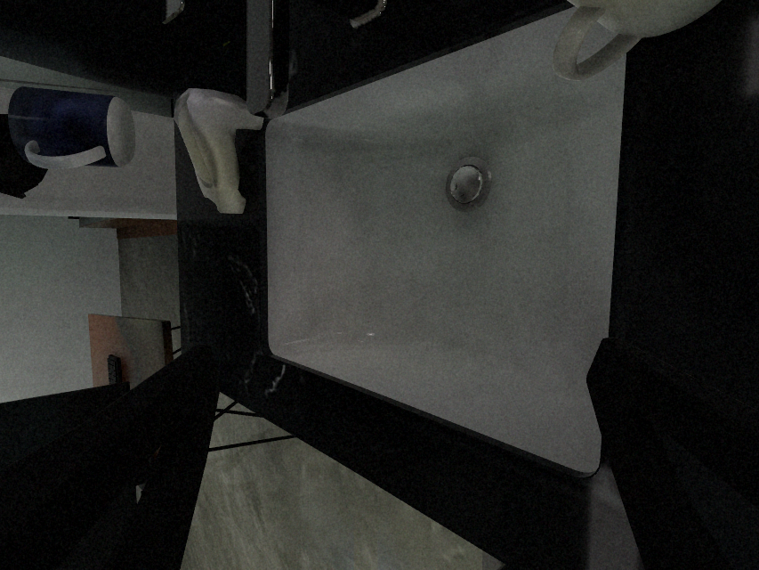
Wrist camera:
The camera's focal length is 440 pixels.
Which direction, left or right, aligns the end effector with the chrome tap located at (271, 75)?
left

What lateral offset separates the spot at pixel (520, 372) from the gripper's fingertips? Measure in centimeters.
15.2 centimeters to the right

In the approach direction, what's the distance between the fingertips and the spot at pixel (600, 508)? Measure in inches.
2.6 inches

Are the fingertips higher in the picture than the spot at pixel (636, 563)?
yes

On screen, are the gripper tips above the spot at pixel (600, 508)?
yes

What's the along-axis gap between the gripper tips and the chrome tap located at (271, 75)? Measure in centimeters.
27.0 centimeters

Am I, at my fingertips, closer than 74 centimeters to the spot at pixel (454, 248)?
yes

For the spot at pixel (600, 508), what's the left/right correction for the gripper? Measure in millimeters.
137 millimeters to the right

